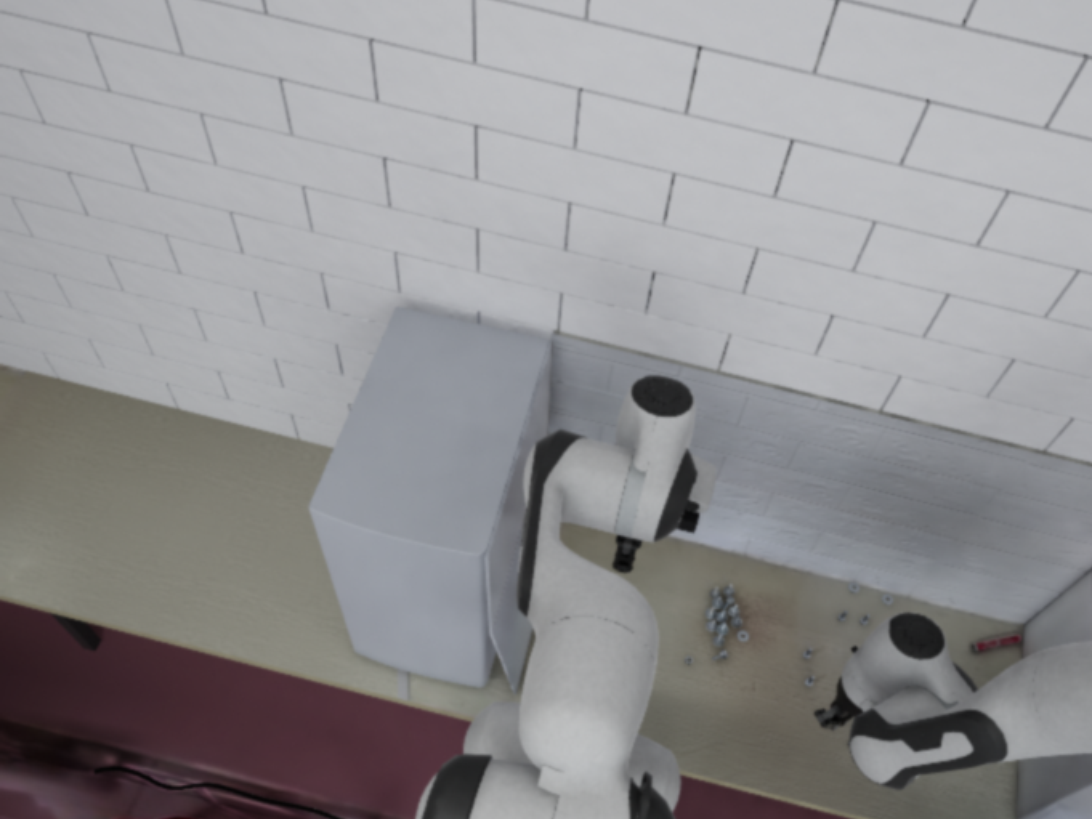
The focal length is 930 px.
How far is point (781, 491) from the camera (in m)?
1.49
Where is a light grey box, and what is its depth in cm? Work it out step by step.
Location: (408, 459)
Edge pixels: (320, 476), (500, 507)
Span in the image = sqrt((500 - 320)^2 + (507 - 476)^2) = 183 px
Real span ≈ 22.3 cm
Distance = focal length * real span / span in the image = 930 * 22.3 / 183 = 113.3 cm
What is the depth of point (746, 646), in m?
1.57
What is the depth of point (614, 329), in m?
1.27
